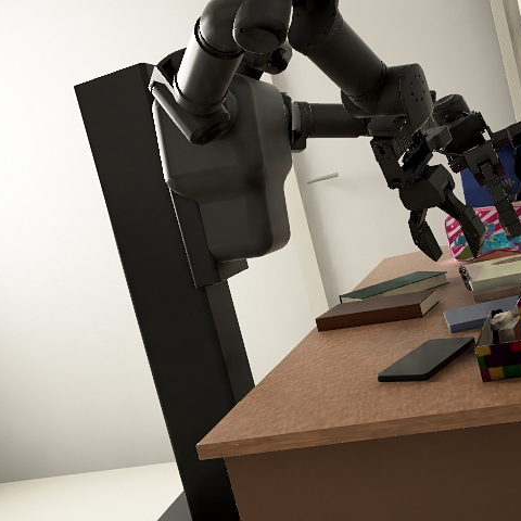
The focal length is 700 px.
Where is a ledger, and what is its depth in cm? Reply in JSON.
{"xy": [347, 313], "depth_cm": 121.3}
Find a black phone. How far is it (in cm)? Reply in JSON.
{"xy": [440, 357], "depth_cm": 85.9}
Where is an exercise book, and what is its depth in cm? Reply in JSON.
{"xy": [493, 293], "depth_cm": 115.0}
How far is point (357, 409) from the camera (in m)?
0.773
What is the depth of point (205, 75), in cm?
108.1
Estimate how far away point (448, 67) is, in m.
2.432
